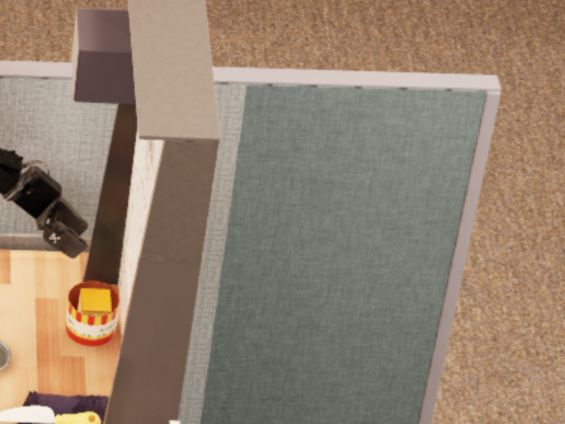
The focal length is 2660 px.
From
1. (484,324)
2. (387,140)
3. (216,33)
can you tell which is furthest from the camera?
(216,33)

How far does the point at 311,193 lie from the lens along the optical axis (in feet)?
11.401

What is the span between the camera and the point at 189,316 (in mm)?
2990

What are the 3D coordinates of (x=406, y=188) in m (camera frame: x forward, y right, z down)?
(3.489, 0.163, -0.031)

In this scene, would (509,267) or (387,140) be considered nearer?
(387,140)

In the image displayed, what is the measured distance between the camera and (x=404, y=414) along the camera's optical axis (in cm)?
374.2

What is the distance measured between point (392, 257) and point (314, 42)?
3.981 feet

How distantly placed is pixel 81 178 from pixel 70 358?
0.254m

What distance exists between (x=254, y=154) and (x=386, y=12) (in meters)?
1.434

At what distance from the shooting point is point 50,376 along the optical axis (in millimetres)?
3266

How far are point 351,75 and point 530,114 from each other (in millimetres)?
1295

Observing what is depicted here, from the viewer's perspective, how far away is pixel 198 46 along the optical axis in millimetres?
2934

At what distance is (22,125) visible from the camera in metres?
3.349

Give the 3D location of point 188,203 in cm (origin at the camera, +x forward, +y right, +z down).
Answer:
(287.7, -10.2, -0.9)

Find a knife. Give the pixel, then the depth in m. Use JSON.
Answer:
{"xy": [28, 417], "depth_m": 3.182}

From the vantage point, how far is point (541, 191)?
4487 mm

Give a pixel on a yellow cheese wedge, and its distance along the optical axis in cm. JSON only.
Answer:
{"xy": [92, 297], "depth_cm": 329.1}

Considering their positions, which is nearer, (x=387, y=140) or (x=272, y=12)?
(x=387, y=140)

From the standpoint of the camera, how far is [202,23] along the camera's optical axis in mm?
2966
